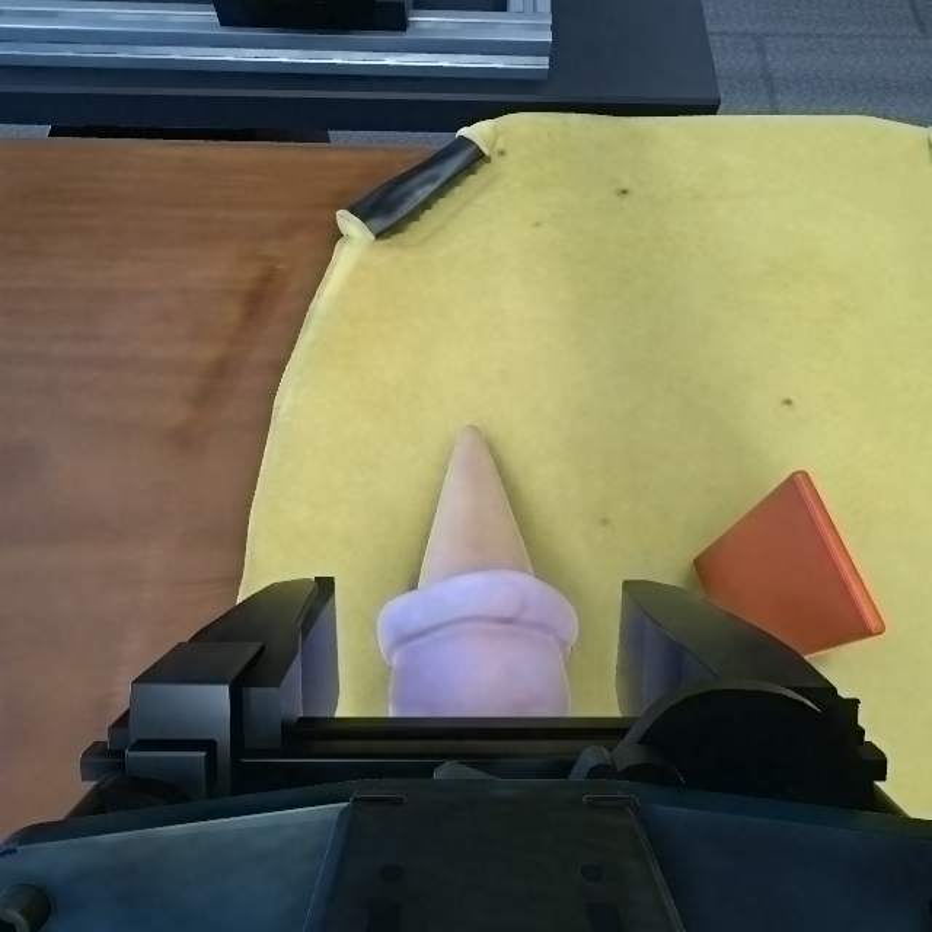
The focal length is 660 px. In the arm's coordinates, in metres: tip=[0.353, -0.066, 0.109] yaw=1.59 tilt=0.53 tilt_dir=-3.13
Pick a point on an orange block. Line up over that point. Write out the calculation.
Orange block: pixel (762, 562)
Going straight down, the gripper lands at: (476, 662)
Offset right in the picture ≈ 0.056 m
Offset up in the picture ≈ 0.015 m
Picture right, in the arm's axes = (cos(yaw), sin(yaw)) = (cos(1.59), sin(1.59)) = (-0.019, 1.000)
Picture up, in the arm's axes = (-sin(yaw), cos(yaw)) = (-1.000, -0.019)
Move = offset right × picture right + offset up × picture up = 0.056 × (-0.019, 1.000) + 0.015 × (-1.000, -0.019) = (-0.016, 0.056) m
New position = tip + move = (0.353, -0.066) + (-0.016, 0.056) = (0.337, -0.010) m
Distance to move = √((-0.016)² + 0.056²) = 0.058 m
Lined up before moving (within 0.02 m)? 0.058 ≥ 0.02, so no
